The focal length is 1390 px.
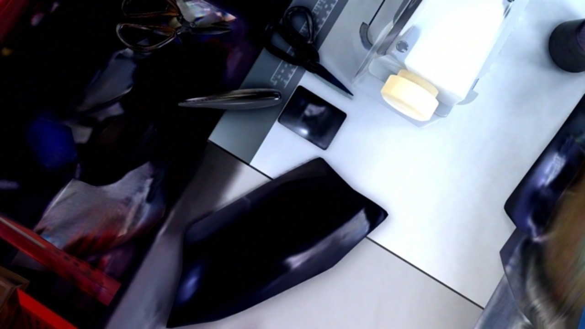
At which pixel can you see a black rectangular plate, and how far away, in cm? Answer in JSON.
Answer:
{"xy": [308, 115], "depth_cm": 203.5}

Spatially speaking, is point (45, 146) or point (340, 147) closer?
point (340, 147)

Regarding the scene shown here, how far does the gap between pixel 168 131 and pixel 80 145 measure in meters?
0.15

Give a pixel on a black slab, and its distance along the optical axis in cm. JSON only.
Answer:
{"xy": [250, 255], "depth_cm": 198.3}

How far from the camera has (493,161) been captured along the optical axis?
206.4 centimetres

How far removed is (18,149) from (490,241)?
0.79 metres

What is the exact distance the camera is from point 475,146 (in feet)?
6.77

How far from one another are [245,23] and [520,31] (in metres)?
0.51

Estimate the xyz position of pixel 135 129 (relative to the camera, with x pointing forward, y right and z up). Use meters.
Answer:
(2.315, -0.262, 0.058)

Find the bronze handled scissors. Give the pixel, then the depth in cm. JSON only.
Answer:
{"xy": [186, 30], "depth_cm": 231.5}

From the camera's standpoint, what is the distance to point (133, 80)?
2.31m

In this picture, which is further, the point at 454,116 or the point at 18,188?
the point at 18,188

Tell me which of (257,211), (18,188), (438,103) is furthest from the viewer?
(18,188)

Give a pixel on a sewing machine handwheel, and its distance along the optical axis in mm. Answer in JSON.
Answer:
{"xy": [413, 98], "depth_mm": 1837}

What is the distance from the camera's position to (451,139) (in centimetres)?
205.9

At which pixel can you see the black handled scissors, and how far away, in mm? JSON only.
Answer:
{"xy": [323, 76], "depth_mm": 2038}

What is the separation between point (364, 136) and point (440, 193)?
0.14 meters

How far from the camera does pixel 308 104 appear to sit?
2036mm

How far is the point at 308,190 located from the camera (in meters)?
2.01

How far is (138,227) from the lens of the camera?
2281 millimetres

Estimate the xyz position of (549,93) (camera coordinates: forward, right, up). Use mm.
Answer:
(2082, 386, 106)

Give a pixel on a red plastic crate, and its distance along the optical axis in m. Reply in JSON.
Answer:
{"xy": [55, 258], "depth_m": 2.150}

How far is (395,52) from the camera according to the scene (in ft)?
5.99
